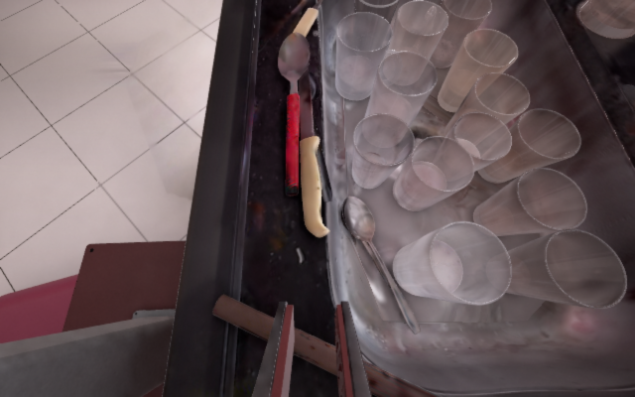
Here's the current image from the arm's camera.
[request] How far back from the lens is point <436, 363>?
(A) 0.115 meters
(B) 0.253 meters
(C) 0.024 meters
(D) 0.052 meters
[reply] B
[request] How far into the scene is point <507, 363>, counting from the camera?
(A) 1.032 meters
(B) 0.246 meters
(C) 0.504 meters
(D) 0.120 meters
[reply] B
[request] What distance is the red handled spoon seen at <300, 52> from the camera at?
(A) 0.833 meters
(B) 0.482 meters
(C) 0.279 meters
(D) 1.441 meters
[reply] C
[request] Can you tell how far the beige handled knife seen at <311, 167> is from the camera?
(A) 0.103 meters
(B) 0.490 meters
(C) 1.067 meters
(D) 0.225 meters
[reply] D
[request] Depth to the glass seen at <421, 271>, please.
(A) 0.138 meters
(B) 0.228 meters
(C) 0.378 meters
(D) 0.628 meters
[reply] B
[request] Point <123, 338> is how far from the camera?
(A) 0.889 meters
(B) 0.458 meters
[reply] B
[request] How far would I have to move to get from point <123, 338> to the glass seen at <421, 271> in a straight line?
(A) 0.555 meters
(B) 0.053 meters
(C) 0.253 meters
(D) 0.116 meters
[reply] A
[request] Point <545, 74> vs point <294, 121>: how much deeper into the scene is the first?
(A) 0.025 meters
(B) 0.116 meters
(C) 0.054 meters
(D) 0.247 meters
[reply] B
